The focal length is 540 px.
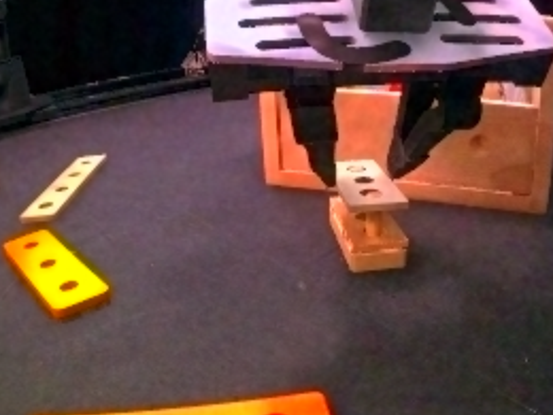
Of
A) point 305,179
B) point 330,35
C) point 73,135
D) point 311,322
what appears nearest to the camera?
point 330,35

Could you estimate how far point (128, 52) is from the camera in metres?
0.972

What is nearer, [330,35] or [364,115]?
[330,35]

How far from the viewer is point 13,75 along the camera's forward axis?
0.693 m

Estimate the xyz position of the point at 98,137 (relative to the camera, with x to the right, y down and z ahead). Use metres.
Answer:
(-0.206, -0.083, 0.604)

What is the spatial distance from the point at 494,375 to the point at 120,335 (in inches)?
6.33

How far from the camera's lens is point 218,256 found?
0.300m

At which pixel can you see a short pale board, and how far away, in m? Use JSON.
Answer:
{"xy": [352, 192], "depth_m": 0.277}

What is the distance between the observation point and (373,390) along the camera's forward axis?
18.9 cm

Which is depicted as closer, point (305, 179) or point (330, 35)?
point (330, 35)

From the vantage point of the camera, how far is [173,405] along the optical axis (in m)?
0.188

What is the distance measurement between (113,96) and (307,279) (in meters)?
0.625

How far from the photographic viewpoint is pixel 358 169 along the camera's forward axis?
31.2cm

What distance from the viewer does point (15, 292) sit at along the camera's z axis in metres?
0.274

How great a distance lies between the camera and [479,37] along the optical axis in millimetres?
208

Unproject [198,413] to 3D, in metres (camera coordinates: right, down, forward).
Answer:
(-0.027, 0.070, 0.175)

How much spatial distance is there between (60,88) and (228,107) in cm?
41.0
